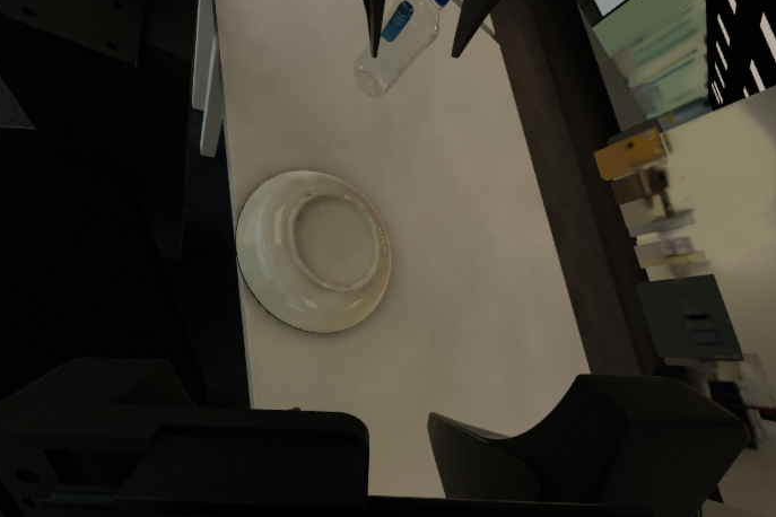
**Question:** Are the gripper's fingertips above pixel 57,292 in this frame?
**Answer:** no

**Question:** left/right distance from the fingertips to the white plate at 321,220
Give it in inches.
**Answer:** left: 1.8 inches

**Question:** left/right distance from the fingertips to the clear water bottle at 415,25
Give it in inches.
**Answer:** right: 2.1 inches

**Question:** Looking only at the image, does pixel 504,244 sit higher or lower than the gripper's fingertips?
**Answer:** higher

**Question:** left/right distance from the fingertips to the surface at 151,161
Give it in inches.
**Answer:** left: 11.8 inches

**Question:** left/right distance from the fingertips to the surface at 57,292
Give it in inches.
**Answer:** left: 14.4 inches

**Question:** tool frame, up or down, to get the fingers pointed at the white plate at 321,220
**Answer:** up

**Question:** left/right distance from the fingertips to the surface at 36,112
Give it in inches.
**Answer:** left: 13.7 inches

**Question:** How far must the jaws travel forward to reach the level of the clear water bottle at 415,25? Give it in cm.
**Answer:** 26.5 centimetres

